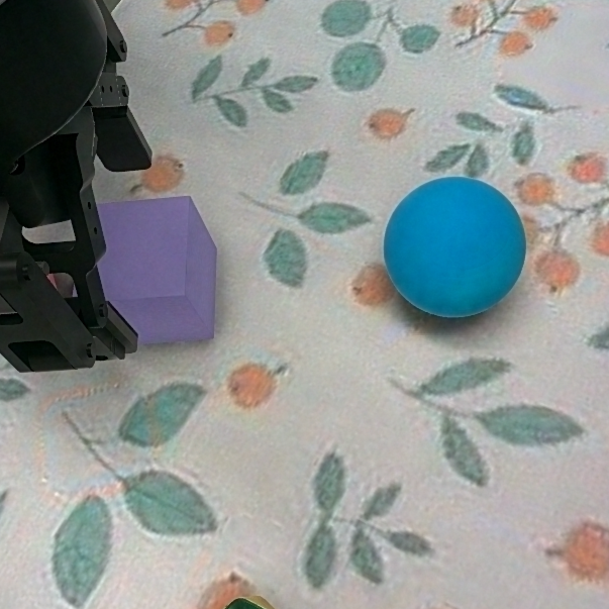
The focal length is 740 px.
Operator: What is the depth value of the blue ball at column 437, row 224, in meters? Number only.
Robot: 0.302
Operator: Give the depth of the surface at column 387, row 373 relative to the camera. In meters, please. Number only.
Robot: 0.342
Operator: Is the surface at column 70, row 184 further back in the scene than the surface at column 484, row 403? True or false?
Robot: False.
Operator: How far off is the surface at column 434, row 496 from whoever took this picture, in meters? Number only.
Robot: 0.316
